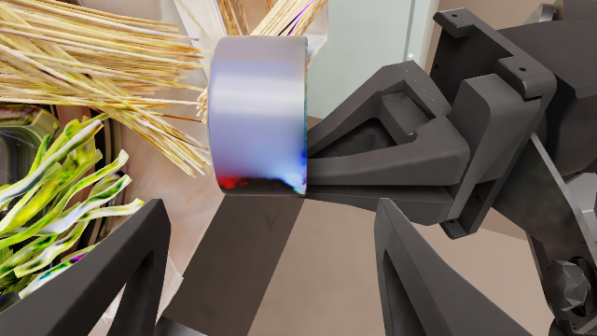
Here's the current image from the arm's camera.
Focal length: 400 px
How far are the pincers' tips from the thin beige stick at (69, 44), in centimeters?
22
how far is point (82, 28) off the gripper centerline, left or right, in centimeters?
left: 14
In which direction and by how much should the end effector translate sideways to align with point (516, 168), in centimeters?
right: 10
Determine the left-right offset of point (491, 148) from the fingertips. In centimeters, please.
right: 9
From the tips of the fingers, how far forward along the approach axis is point (82, 28), in centimeters?
18
